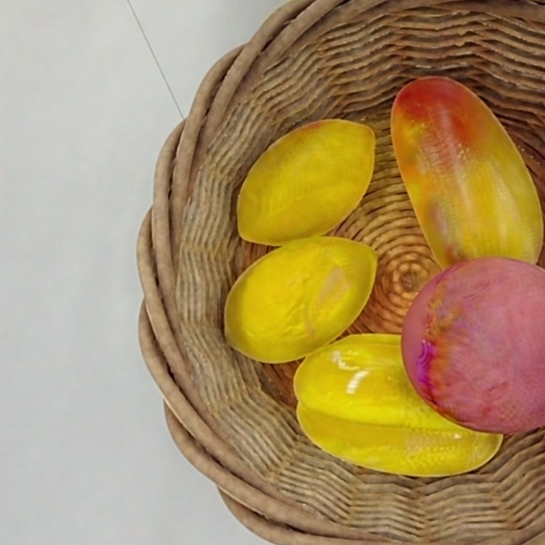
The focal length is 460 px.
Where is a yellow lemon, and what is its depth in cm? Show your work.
Position in the image: (320, 177)
Opposite edges: (243, 182), (369, 182)
Size in pixels = 369 - 243 = 126 px
Real size ~ 5.8 cm
Depth = focal length * real size / size in pixels = 460 * 5.8 / 126 = 21.2 cm
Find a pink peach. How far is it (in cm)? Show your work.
Position in the image: (508, 380)
Opposite edges: (496, 256), (496, 434)
Size in pixels = 434 - 256 = 178 px
Real size ~ 5.7 cm
Depth = focal length * real size / size in pixels = 460 * 5.7 / 178 = 14.7 cm
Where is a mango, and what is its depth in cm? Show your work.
Position in the image: (483, 186)
Opposite edges: (409, 196), (519, 155)
Size in pixels = sqrt((519 - 409)**2 + (196 - 155)**2) = 117 px
Real size ~ 4.7 cm
Depth = focal length * real size / size in pixels = 460 * 4.7 / 117 = 18.5 cm
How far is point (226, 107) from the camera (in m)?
0.159
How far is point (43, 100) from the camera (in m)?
0.305
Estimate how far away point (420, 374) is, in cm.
15.2
